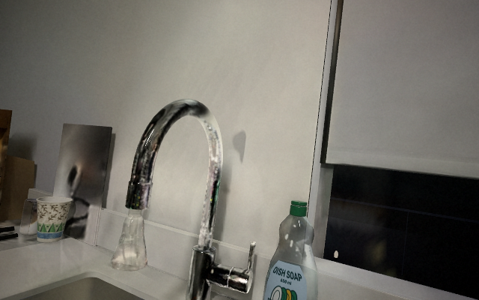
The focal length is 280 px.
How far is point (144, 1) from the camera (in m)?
0.823
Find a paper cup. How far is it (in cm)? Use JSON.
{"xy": [55, 224], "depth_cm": 78.1}
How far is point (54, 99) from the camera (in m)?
0.993
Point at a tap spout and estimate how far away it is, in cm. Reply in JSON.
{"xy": [173, 109], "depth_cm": 40.4}
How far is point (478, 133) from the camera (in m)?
0.490
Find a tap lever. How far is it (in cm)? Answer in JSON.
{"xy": [241, 279], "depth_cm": 52.1}
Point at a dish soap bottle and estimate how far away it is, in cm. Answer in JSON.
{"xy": [296, 251], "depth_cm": 48.5}
